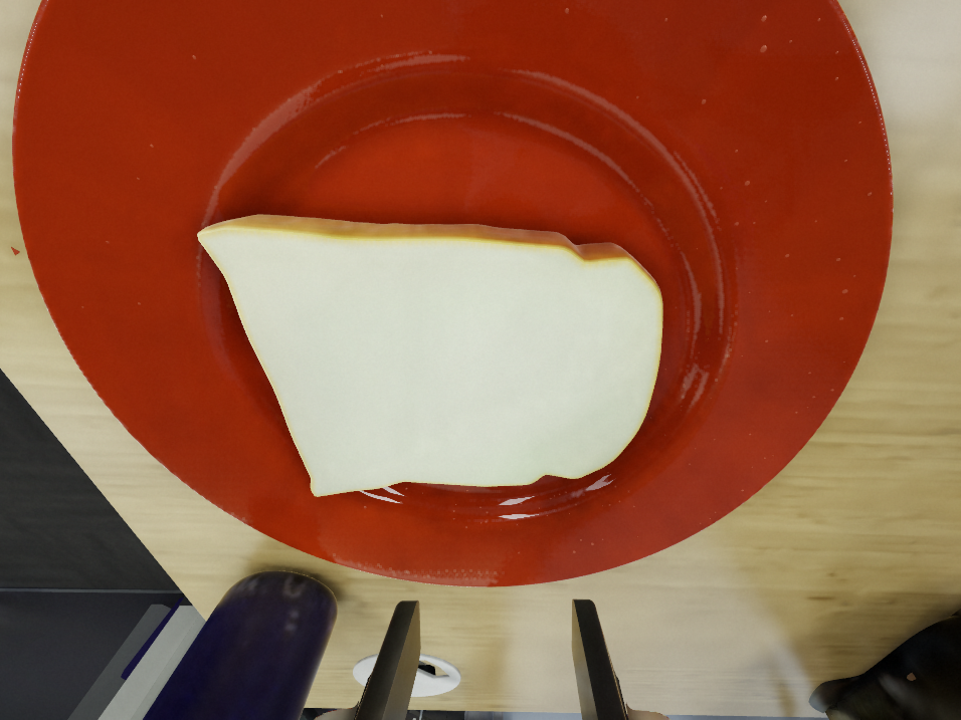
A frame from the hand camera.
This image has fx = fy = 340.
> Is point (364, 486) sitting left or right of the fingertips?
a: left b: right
a
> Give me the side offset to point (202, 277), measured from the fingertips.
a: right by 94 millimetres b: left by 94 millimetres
b
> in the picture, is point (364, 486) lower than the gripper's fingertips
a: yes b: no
b
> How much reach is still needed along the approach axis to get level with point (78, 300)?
5 millimetres
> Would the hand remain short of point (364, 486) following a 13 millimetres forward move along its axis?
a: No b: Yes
b
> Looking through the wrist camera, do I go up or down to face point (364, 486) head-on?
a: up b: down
a
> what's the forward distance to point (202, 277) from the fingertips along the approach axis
13 millimetres
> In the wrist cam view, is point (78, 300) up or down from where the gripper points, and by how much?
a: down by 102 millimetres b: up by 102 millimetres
b
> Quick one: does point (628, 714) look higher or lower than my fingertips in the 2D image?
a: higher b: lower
b
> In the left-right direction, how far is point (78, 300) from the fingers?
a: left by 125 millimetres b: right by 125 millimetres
a
